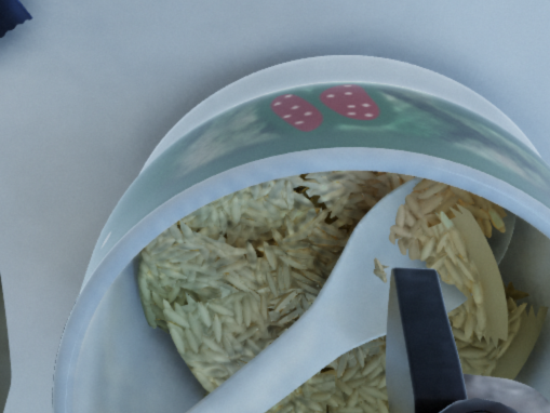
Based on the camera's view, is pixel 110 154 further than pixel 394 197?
Yes

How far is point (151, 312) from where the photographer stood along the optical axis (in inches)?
11.89

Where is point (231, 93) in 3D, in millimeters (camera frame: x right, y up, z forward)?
(-10, 26, 275)

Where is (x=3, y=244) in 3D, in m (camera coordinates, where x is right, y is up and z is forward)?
(-0.074, -0.010, 0.326)

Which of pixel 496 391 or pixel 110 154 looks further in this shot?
pixel 110 154

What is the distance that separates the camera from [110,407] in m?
0.27

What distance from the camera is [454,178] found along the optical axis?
0.708 feet

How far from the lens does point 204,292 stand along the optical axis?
0.30 meters

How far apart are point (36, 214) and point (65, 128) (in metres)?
0.03

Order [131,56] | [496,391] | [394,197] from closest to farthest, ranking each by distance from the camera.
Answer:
[496,391]
[394,197]
[131,56]

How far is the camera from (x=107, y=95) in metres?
0.31

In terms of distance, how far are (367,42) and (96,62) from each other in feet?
0.22

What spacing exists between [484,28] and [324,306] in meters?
0.08

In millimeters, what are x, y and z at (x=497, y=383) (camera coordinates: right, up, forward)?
(30, -24, 162)

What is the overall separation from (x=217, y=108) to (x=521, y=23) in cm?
8.0

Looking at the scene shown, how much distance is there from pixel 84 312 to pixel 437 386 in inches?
3.67

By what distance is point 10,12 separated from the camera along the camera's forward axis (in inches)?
11.11

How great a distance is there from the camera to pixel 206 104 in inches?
10.98

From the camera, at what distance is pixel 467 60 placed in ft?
0.98

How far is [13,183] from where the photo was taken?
1.043 feet

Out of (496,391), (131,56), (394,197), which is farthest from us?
(131,56)

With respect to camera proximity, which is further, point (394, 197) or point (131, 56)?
point (131, 56)

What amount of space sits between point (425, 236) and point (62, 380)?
97 mm
